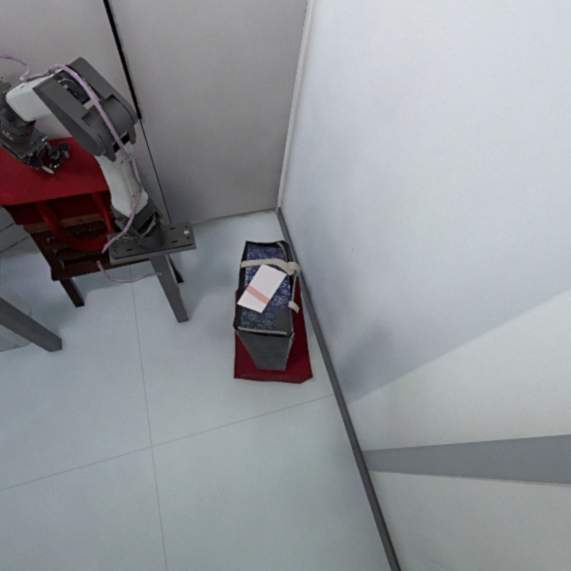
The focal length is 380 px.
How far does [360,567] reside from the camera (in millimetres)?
1225

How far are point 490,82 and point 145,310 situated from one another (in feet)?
4.429

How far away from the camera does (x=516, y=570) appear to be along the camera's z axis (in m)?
0.635

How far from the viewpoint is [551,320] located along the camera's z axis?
0.466m

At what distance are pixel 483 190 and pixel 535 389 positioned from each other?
28.0cm

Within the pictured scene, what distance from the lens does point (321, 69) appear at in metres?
0.952

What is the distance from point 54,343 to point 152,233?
2.407 feet

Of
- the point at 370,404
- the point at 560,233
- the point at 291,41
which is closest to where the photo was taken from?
the point at 560,233

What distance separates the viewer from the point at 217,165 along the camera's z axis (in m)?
1.339

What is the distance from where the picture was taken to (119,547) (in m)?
1.183

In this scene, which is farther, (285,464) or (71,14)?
(285,464)

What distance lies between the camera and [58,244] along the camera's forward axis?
1134mm

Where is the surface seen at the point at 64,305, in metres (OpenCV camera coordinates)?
(-0.852, 0.075, 1.468)

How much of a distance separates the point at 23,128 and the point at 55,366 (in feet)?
2.954

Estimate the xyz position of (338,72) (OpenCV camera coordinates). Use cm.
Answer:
(12.3, -49.7, 86.6)

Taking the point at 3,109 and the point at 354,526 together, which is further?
the point at 354,526

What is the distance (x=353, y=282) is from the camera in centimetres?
105.0
